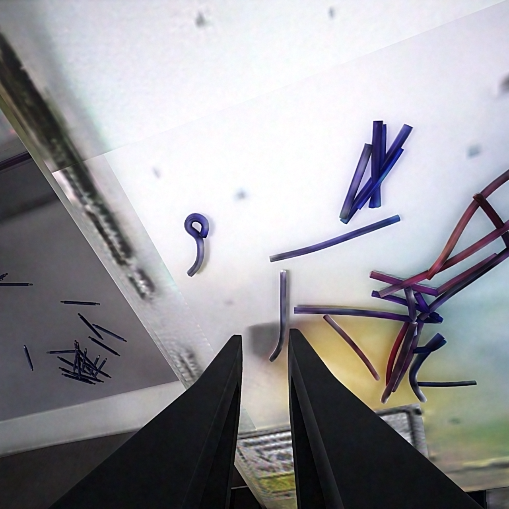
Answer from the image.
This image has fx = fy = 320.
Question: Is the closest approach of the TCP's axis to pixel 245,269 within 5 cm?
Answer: yep

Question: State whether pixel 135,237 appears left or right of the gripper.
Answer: left

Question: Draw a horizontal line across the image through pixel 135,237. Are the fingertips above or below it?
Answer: below

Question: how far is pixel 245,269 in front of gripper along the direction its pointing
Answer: ~0.2 in

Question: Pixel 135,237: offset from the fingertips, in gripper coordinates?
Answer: 1.6 in to the left, then 1.5 in up, then 0.2 in forward

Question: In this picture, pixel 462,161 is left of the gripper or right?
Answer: right

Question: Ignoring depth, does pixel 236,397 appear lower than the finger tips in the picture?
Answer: yep

